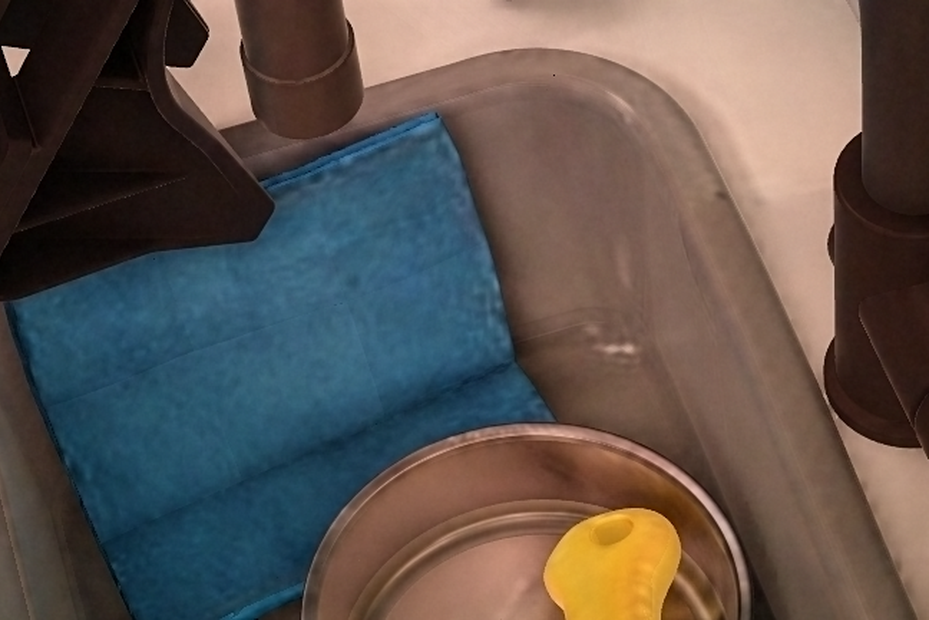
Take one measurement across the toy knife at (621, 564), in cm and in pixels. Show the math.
Real span: about 3.0 cm
Endpoints: (546, 564), (679, 564)
Span in pixels = 679 - 546 = 133 px
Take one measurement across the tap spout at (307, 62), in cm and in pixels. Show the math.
Real span: about 2.3 cm
Endpoints: (245, 74), (358, 54)
Span in pixels = sqrt((358 - 245)^2 + (74 - 54)^2) = 115 px
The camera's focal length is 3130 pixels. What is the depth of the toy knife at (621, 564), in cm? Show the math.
Depth = focal length * real span / span in pixels = 3130 * 3.0 / 133 = 70.6 cm
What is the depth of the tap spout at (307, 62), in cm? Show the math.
Depth = focal length * real span / span in pixels = 3130 * 2.3 / 115 = 62.6 cm
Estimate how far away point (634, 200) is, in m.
0.730
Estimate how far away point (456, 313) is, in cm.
74.0
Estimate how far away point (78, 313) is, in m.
0.719
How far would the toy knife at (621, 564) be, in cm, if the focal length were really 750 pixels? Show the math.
Depth = focal length * real span / span in pixels = 750 * 3.0 / 133 = 16.9 cm
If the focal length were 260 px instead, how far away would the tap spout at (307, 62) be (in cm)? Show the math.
Depth = focal length * real span / span in pixels = 260 * 2.3 / 115 = 5.2 cm
